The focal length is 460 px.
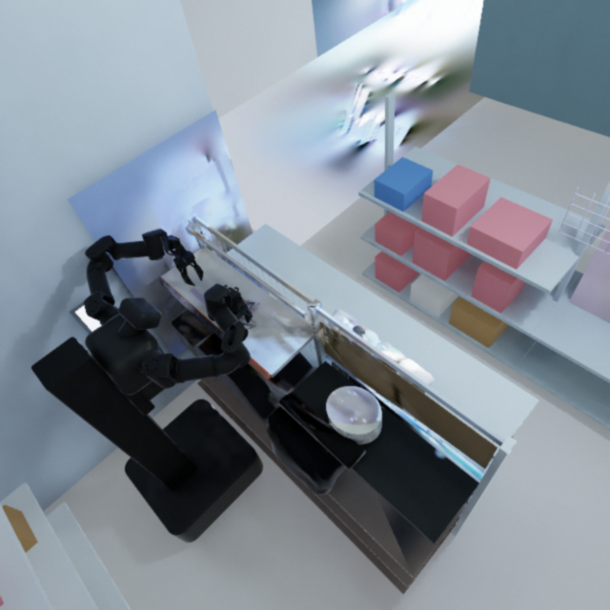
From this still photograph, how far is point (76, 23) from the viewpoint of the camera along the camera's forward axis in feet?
5.622

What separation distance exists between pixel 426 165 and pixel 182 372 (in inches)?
87.16

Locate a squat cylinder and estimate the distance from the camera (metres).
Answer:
(359, 403), 2.063 metres

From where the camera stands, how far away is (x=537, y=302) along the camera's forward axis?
281.2 centimetres

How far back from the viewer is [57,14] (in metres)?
1.659

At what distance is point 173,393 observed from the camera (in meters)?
3.293

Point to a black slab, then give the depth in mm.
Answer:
(348, 453), 1980 mm

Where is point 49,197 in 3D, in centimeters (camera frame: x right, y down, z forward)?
(-108.6, -45.5, 197.0)

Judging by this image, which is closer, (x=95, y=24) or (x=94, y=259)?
(x=95, y=24)

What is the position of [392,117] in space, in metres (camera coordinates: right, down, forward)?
(0.538, -1.156, 2.864)

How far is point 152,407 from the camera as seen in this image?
2054mm

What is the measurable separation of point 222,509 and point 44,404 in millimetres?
1151

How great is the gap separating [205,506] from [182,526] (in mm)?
150

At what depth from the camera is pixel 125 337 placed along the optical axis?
181.5 cm

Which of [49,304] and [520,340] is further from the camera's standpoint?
[520,340]

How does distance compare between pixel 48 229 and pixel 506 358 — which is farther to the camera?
pixel 506 358

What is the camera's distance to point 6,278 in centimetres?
202.0

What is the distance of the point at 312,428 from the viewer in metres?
2.070

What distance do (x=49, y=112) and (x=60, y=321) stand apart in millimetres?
1008
